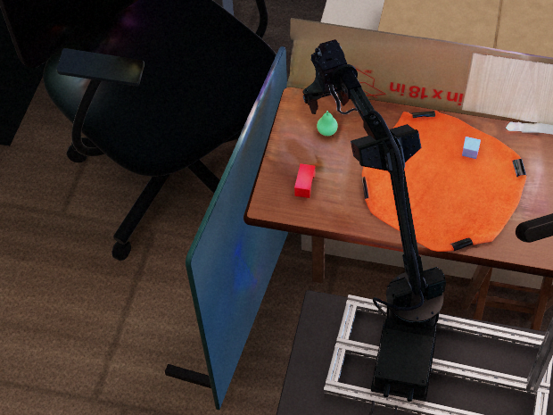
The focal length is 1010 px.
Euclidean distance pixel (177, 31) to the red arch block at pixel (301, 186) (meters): 0.80
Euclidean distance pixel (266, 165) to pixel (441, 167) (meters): 0.34
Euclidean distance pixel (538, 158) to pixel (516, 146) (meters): 0.05
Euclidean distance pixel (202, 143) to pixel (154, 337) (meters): 0.54
